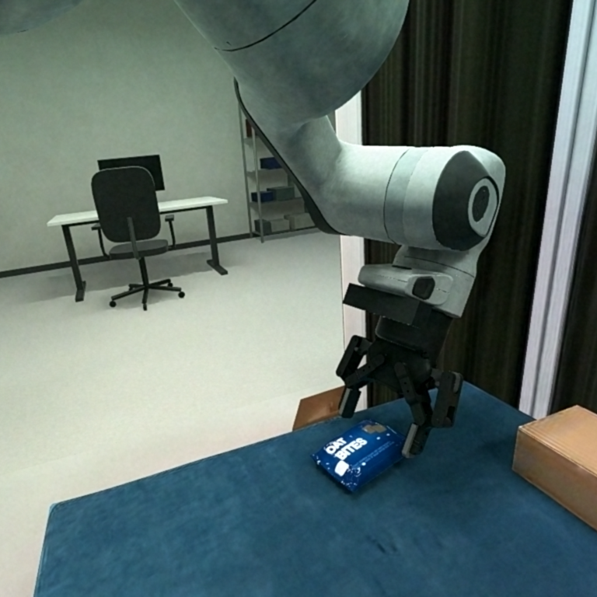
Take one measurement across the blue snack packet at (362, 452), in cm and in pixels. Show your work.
Real span ≈ 6.4 cm
Opposite edges: (347, 430), (378, 474)
Span in the image = √((378 - 347)² + (474 - 430)²) = 54 px
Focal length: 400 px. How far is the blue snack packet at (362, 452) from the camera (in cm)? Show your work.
Depth = focal length × real span / span in the image = 400 × 6.4 / 54 = 47.4 cm
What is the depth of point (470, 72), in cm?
80.2
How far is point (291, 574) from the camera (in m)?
0.355
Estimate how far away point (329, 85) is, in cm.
21.9
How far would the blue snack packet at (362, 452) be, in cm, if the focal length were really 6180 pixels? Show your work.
Depth = focal length × real span / span in the image = 6180 × 6.4 / 54 = 732.4 cm
